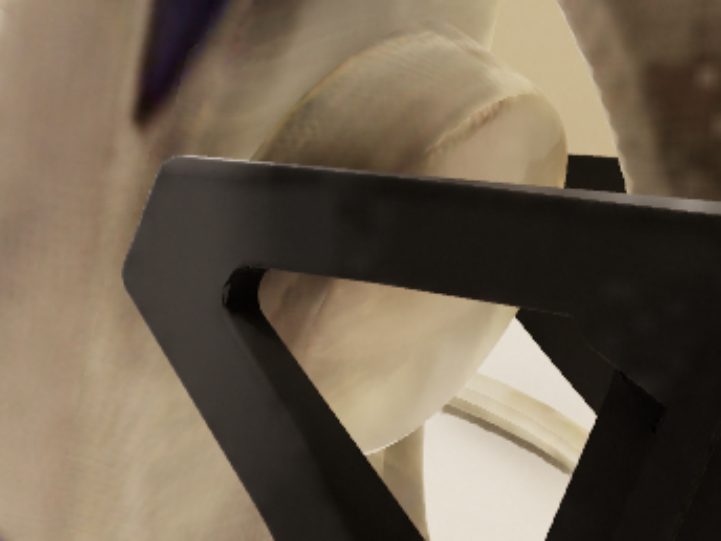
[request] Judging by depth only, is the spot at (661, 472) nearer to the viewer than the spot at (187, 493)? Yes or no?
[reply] Yes.
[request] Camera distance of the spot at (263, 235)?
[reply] 27.0 cm.
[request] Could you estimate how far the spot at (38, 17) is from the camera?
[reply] 28.3 cm.
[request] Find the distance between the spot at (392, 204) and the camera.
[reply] 25.8 cm.
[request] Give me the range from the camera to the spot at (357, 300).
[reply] 29.5 cm.
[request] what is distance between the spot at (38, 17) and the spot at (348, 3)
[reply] 3.2 cm.
